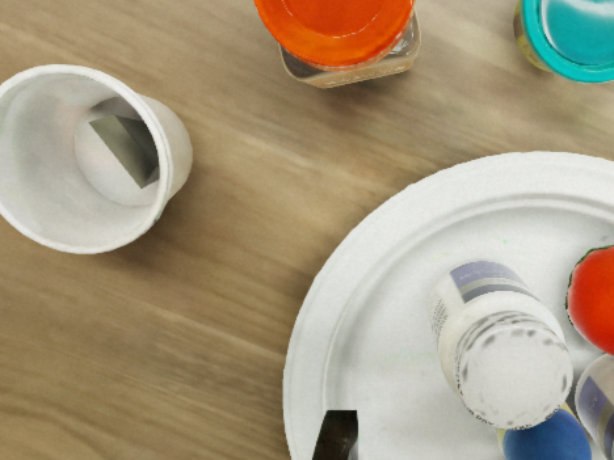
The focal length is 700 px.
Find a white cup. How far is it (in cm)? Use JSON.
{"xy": [20, 159], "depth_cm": 25.0}
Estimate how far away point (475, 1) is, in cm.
28.3
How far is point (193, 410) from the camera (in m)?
0.328
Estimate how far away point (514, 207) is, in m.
0.293
